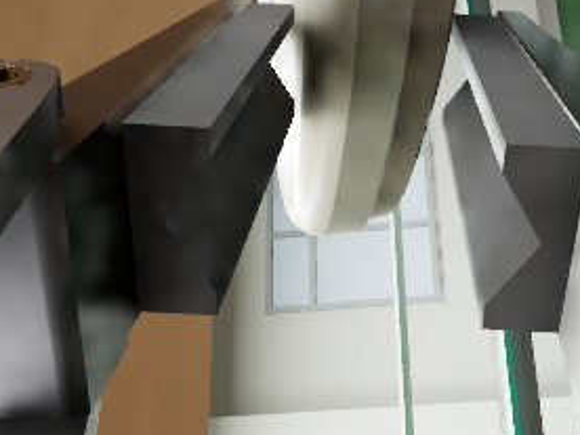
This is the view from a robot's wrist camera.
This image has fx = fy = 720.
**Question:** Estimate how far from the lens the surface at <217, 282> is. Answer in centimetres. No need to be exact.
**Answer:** 7cm.

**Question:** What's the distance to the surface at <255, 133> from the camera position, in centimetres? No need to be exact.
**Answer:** 10cm.

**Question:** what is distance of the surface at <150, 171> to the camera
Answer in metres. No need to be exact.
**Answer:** 0.07m.

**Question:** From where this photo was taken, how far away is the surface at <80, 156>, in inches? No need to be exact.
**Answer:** 2in.

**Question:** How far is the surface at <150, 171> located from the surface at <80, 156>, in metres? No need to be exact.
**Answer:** 0.01m.

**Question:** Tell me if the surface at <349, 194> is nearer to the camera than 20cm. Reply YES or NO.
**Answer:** YES.

